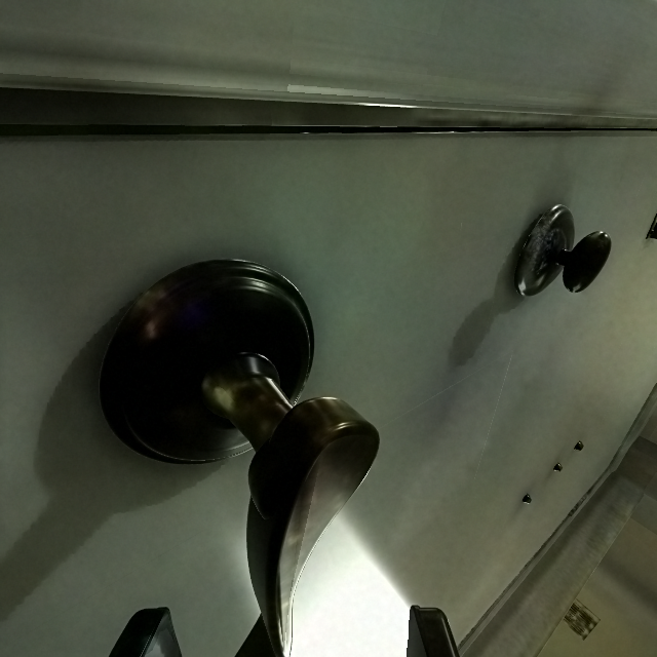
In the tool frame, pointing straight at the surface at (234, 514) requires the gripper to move down.
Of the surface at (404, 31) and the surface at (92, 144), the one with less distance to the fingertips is the surface at (92, 144).
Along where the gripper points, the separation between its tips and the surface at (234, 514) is 5.6 cm.
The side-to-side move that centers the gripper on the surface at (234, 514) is 3.1 cm left.
